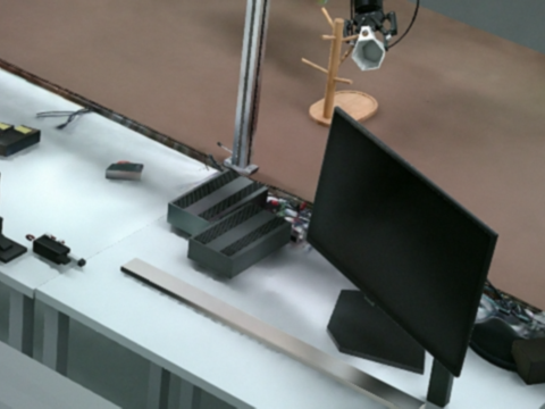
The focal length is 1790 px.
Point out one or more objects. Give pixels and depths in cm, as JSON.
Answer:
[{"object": "wooden rack", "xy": [348, 99], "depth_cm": 479.4}, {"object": "white cup", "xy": [361, 53], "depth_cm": 463.2}, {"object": "small box", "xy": [136, 170], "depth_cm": 435.0}, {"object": "black rectangular box", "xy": [541, 351], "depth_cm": 379.1}]

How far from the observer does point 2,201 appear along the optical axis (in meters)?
4.22

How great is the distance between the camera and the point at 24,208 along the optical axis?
420.2cm

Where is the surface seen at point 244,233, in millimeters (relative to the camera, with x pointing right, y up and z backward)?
(-63, -66, -4084)

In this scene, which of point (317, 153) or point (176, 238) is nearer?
point (176, 238)

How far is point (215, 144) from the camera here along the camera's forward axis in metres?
4.53

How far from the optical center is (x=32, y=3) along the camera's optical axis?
16.846 feet

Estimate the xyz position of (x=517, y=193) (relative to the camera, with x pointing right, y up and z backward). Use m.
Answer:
(0.611, 0.027, -4.466)

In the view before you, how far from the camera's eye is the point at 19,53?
4.86 meters

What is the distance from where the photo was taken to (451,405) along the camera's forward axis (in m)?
3.70

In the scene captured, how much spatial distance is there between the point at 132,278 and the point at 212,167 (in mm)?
566

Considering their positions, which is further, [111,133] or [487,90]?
[487,90]

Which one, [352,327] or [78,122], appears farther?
[78,122]

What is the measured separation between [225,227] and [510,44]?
147.7cm

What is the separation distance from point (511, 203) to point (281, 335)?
869 millimetres

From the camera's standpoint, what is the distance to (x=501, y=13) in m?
5.84

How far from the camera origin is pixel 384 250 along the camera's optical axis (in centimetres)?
369.9

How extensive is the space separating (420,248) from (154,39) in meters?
1.65
